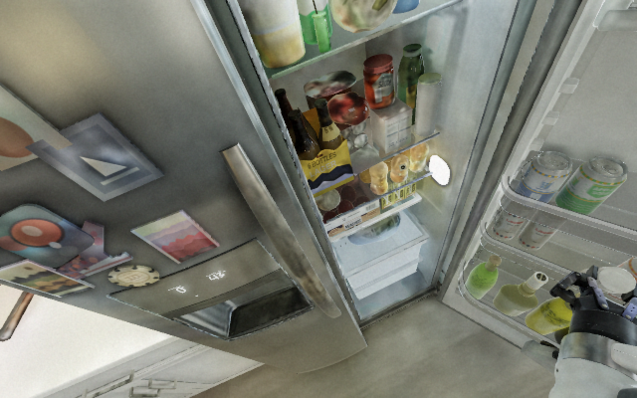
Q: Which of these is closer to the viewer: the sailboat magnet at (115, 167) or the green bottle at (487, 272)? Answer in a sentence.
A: It's the sailboat magnet.
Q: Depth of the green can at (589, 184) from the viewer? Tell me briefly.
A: Depth: 47.4 cm.
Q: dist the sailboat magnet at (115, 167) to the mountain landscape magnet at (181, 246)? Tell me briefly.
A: Around 14.1 cm, point to point.
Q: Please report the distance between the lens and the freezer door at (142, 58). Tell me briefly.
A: 19.7 cm from the camera.
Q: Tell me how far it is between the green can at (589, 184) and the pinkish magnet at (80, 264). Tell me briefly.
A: About 84.1 cm, straight-line.
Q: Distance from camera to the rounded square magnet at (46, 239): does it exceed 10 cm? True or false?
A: true
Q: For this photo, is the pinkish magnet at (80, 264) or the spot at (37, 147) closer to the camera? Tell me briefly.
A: The spot at (37, 147), by the look of it.
